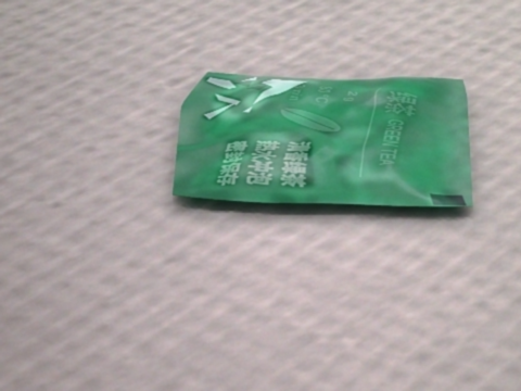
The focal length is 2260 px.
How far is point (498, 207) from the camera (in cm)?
71.3
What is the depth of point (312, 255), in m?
0.682
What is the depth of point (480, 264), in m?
0.682
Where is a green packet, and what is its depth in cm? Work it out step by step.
Position in the image: (334, 152)
Edge pixels: (178, 136), (469, 142)
Apparent size = √((469 − 178)² + (142 − 136)²) = 291 px
Real size ≈ 9.5 cm
Depth = focal length × real size / apparent size = 2260 × 9.5 / 291 = 73.8 cm
